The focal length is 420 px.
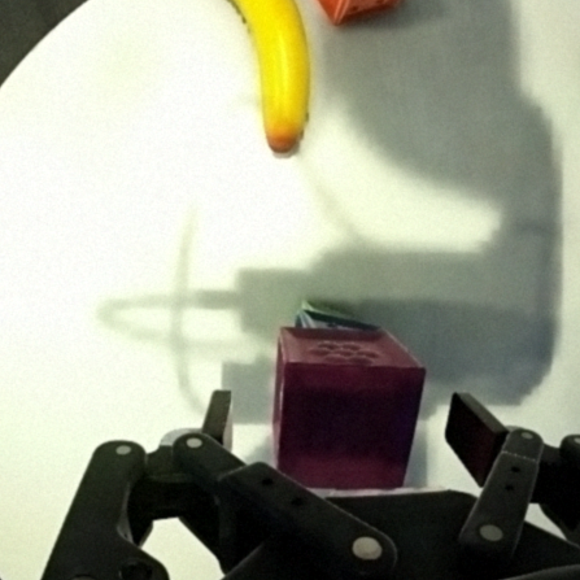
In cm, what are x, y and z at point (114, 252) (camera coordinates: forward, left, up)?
(29.3, 12.8, 2.9)

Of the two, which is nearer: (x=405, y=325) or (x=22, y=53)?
(x=405, y=325)

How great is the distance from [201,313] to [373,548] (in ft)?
0.84

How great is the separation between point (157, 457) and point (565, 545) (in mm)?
105

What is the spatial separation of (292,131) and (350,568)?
25.5 cm

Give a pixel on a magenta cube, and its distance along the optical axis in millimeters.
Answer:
[349, 383], 153 millimeters

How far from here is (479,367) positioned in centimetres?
32.6

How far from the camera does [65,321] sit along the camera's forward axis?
29.9 cm

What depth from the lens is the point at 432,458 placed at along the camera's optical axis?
13.27 inches

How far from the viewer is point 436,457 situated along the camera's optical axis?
1.106 feet

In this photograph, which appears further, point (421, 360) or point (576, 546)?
point (421, 360)

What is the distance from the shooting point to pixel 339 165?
294 mm

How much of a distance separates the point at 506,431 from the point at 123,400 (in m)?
0.28

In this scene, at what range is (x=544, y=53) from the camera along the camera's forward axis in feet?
0.94

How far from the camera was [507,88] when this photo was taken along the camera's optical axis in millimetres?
290

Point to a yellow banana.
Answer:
(271, 35)

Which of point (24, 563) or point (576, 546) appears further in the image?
point (24, 563)

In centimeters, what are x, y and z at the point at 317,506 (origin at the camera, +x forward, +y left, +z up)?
(7.6, -0.6, -4.3)

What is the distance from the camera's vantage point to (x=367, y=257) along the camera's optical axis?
306 millimetres
